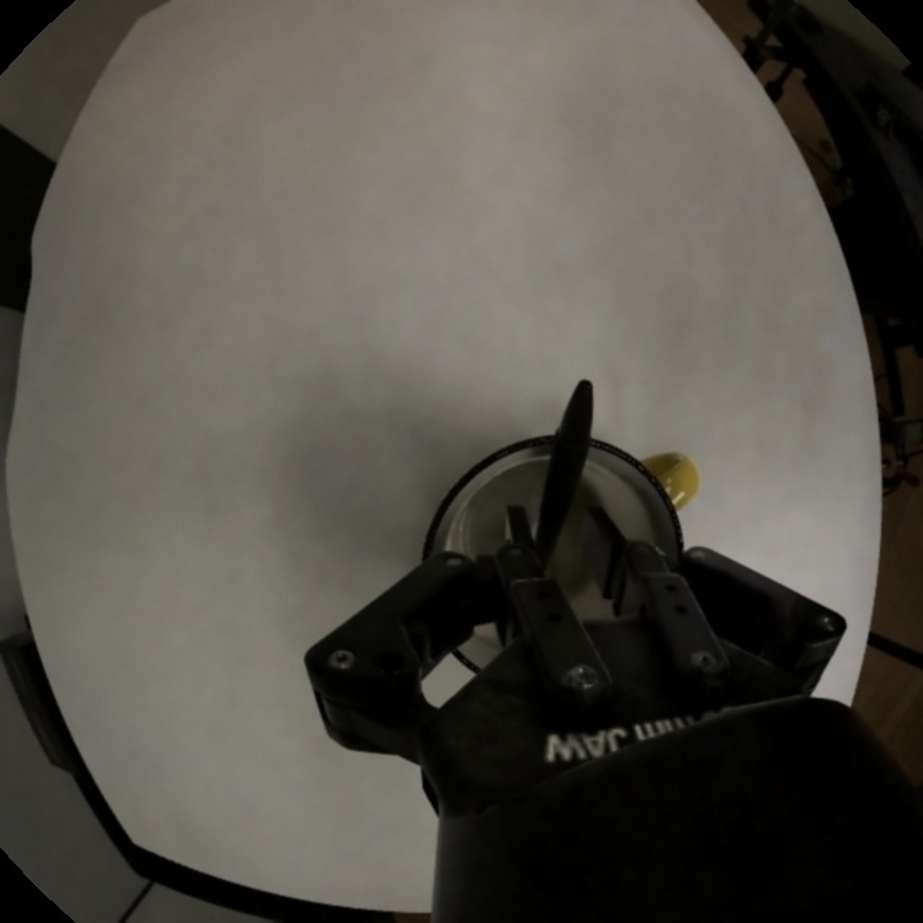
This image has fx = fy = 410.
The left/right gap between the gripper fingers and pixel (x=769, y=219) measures 19.6 cm right.
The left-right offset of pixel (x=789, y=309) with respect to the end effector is 19.6 cm right.
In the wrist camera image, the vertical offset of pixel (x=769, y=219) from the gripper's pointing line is 19.1 cm up.
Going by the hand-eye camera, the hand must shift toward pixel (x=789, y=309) up.
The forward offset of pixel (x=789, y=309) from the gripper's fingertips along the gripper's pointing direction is 9.5 cm.
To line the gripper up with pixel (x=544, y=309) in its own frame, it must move 9.4 cm up.
